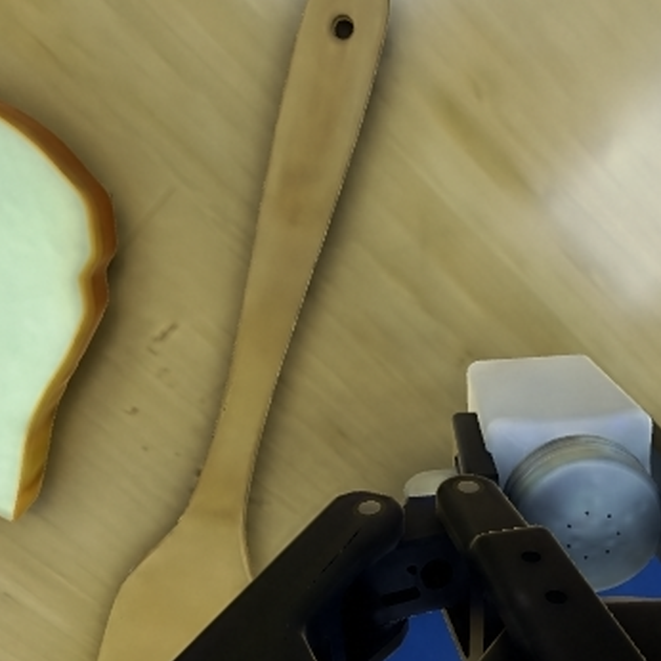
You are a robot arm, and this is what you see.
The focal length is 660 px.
What distance is the wooden spatula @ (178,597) from the robot's fingertips in m?
Answer: about 0.171m
